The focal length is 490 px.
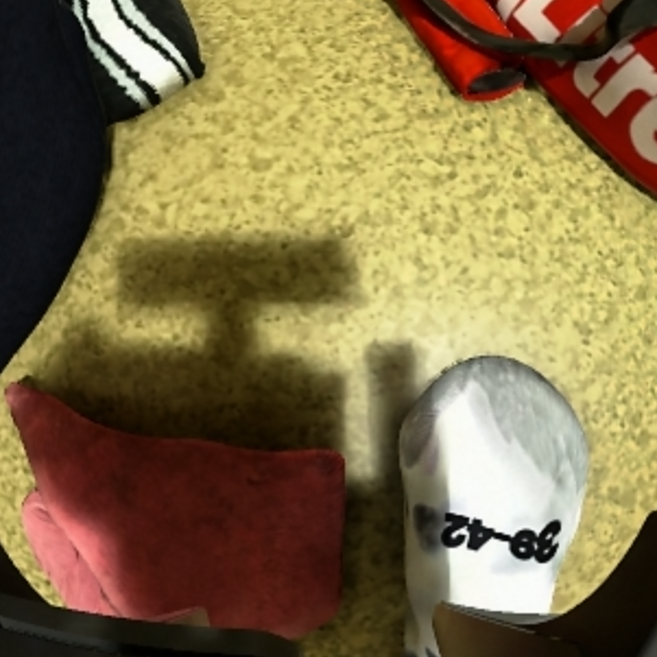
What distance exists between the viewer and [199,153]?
0.213 metres

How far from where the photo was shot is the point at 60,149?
0.178 m

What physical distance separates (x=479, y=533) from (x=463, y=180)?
0.490ft

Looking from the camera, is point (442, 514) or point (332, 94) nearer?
point (442, 514)

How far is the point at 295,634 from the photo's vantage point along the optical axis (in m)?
0.189

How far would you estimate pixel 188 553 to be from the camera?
17.3 cm

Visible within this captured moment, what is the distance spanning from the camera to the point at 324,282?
8.15 inches

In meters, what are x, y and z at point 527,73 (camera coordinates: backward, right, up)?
(-0.208, 0.101, 0.127)

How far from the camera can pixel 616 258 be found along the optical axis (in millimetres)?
201

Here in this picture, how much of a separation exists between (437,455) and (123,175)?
0.190 metres

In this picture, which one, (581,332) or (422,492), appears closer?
(422,492)

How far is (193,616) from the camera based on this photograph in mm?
122

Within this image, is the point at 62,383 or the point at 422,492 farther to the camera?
the point at 62,383

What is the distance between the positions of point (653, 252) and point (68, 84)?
0.930 ft

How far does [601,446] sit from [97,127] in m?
0.272

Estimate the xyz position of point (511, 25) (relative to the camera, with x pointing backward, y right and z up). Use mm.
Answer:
(-192, 90, 145)

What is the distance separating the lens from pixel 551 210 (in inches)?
8.03
